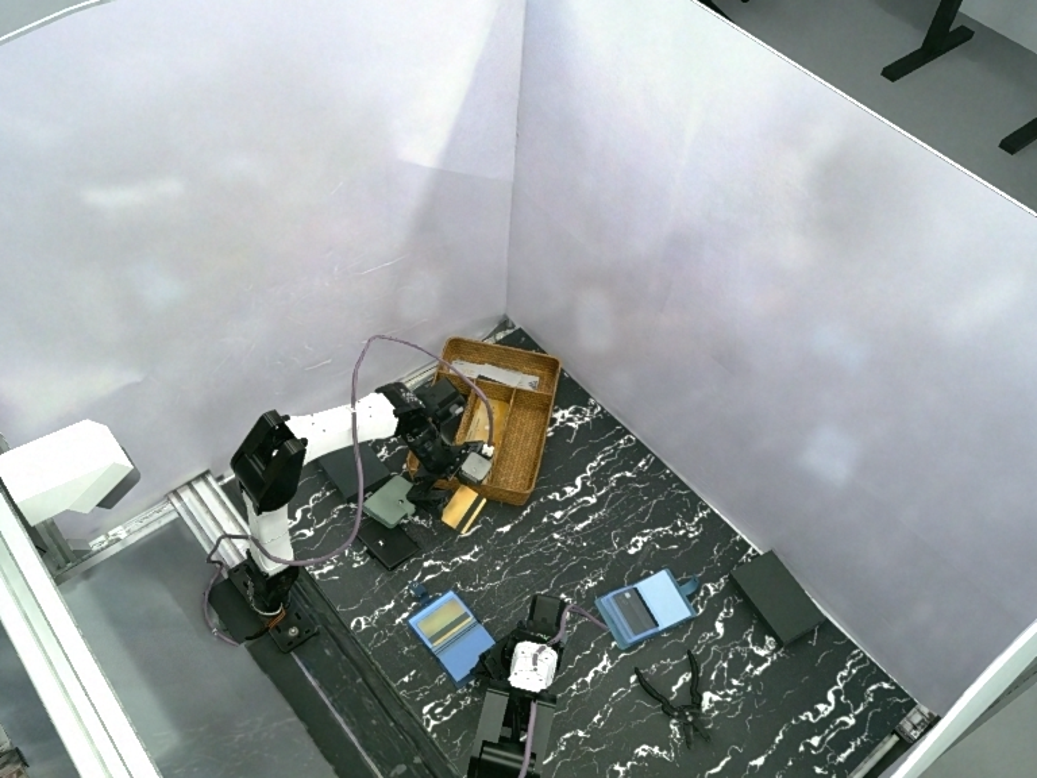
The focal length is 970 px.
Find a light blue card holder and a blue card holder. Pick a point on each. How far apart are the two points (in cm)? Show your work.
Light blue card holder: pixel (627, 607), depth ≈ 176.9 cm
Blue card holder: pixel (430, 626), depth ≈ 173.1 cm
Difference in the image plane ≈ 35.6 cm
Depth difference = 176.9 - 173.1 = 3.8 cm
Total distance = √(difference in the image plane² + depth difference²) = √(35.6² + 3.8²) = 35.8 cm
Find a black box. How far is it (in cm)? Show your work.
Location: (793, 612)
Edges: (749, 562), (804, 634)
Span in pixels = √((804 - 749)² + (634 - 562)²) = 91 px
Real span ≈ 16.1 cm
Distance from the camera = focal length · real span / span in pixels = 970 · 16.1 / 91 = 171.6 cm
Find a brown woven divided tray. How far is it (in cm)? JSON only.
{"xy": [513, 454], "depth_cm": 197.8}
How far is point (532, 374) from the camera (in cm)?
210.9
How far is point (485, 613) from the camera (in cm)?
176.5
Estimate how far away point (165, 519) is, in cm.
185.0
